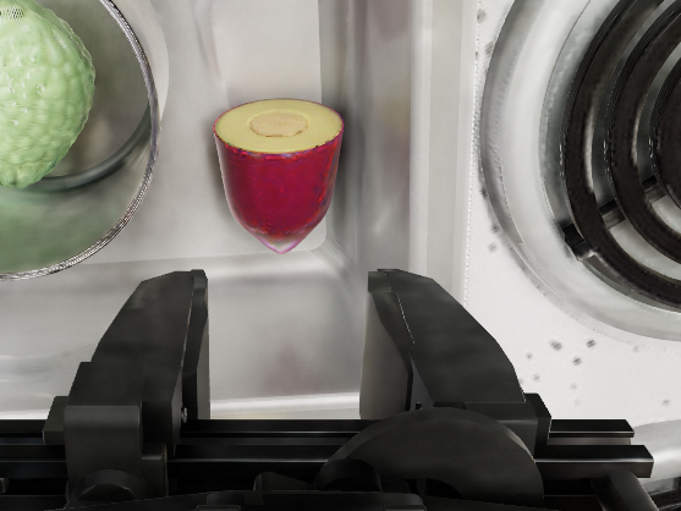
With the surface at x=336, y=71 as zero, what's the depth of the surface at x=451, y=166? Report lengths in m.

-0.049

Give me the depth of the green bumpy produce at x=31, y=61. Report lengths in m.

0.228

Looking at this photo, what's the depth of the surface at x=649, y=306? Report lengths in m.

0.242

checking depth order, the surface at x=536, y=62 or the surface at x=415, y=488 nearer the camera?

surface at x=415, y=488

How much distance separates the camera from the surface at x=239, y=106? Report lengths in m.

0.276

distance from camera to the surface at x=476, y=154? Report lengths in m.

0.231

